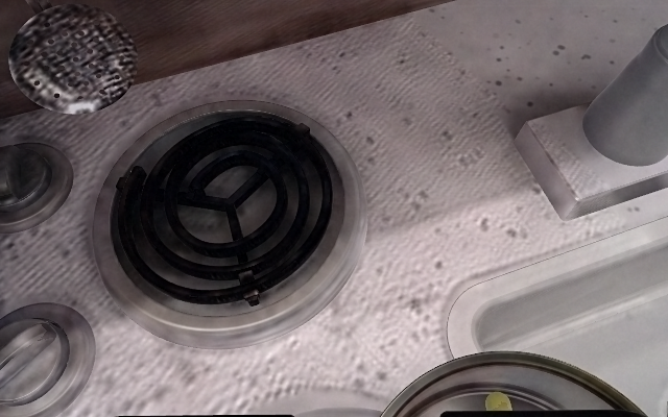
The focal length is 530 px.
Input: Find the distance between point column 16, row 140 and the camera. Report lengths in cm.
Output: I'd say 29.1 cm.
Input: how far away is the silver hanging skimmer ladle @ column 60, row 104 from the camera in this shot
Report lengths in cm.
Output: Roughly 22.2 cm.
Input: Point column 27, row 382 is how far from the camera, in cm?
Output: The depth is 21.6 cm.
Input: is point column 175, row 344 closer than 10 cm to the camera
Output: no
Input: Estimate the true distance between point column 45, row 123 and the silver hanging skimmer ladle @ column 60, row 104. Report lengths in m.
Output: 0.087 m or so.
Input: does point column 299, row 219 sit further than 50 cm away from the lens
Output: no
